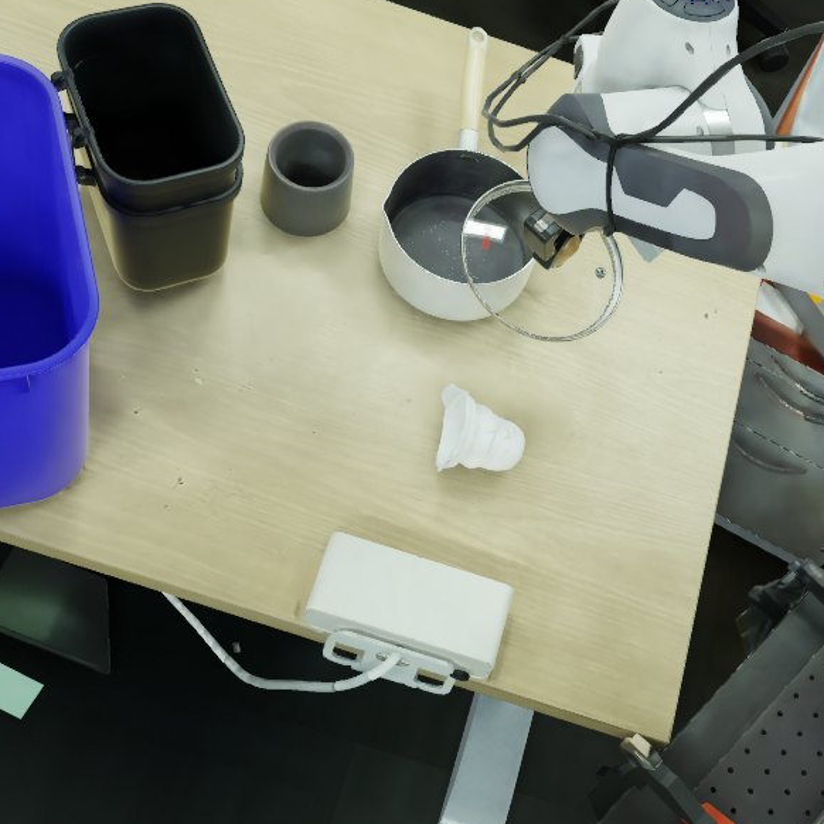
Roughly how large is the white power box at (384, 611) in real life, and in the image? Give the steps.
Actual size: about 17.0 cm
Edges: (312, 589), (498, 648)
Apparent size = sqrt((498 - 312)^2 + (648 - 589)^2) = 195 px
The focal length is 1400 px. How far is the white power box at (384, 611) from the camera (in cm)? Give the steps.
Depth = focal length * actual size / apparent size = 1400 * 17.0 / 195 = 122.1 cm
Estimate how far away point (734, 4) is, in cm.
101.1
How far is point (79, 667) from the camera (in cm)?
192.4
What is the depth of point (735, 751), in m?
1.302
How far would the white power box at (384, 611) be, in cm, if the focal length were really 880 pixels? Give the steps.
Depth = focal length * actual size / apparent size = 880 * 17.0 / 195 = 76.7 cm
